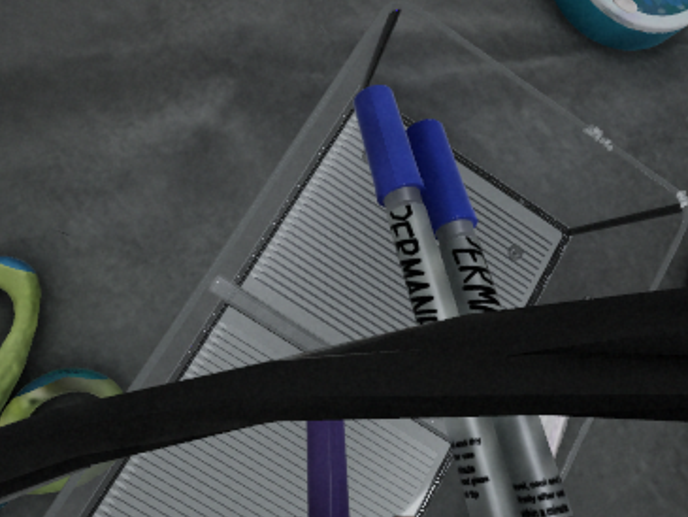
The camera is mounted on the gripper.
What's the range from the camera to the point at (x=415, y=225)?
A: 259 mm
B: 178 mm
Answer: B
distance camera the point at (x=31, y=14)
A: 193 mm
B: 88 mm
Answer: A
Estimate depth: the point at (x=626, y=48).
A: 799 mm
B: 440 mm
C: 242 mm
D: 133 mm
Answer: C
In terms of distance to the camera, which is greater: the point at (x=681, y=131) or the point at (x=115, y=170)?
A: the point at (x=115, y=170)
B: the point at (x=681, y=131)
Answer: B
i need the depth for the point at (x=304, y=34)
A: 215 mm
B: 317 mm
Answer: A
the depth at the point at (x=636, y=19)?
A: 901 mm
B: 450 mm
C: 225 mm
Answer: C
